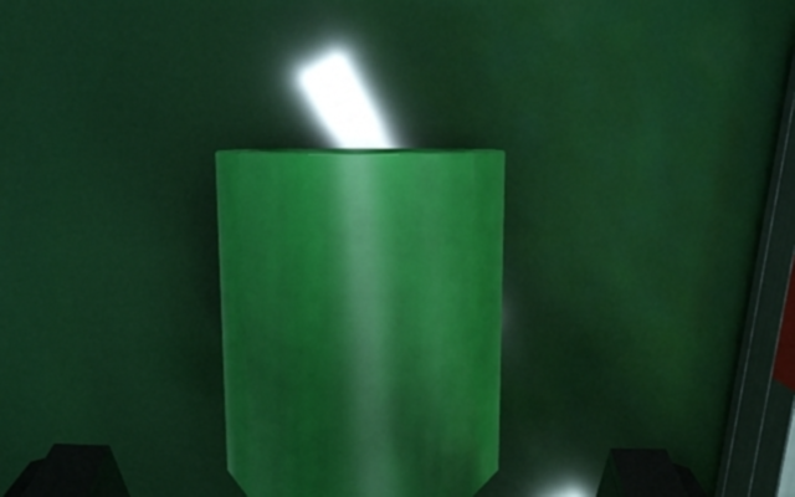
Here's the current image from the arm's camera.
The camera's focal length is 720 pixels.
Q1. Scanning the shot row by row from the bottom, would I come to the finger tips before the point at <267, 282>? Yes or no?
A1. Yes.

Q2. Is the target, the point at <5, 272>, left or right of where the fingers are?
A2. It's left for the point at <5, 272>.

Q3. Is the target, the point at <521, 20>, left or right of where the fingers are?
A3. It's right for the point at <521, 20>.

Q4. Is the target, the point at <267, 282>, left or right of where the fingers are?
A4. It's left for the point at <267, 282>.

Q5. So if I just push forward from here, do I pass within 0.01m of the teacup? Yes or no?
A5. No

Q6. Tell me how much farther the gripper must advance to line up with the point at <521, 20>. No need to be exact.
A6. 0.07m more.

